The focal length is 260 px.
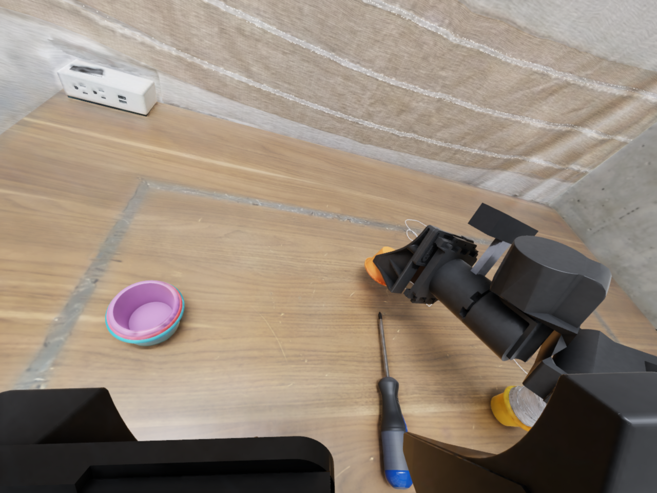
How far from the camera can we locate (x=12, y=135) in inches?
16.50

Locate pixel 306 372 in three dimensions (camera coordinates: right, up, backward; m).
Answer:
(-0.030, -0.169, -0.347)

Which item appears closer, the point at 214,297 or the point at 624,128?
the point at 214,297

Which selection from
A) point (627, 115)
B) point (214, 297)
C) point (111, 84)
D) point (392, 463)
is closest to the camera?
point (392, 463)

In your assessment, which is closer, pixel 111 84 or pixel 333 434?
pixel 333 434

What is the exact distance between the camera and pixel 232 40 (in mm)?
516

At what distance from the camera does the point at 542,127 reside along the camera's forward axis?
723 millimetres

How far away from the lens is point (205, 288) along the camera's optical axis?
0.371m

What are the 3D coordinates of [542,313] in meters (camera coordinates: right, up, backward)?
(0.185, -0.058, -0.222)

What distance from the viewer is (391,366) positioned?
391 millimetres

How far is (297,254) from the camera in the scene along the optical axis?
46.0cm

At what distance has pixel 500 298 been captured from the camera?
25.2 centimetres

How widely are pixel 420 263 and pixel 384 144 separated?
20.08 inches

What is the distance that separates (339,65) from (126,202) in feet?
1.634

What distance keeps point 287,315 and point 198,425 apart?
161 millimetres

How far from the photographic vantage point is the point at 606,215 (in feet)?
2.739

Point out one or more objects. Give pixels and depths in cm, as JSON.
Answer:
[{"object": "pink stacking cup", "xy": [154, 334], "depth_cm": 27.5}, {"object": "purple stacking cup", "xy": [141, 318], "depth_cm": 31.1}, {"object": "yellow stacking cup", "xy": [503, 413], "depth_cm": 37.9}, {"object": "white power outlet box", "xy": [110, 88], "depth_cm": 50.3}]

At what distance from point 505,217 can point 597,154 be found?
0.896 metres
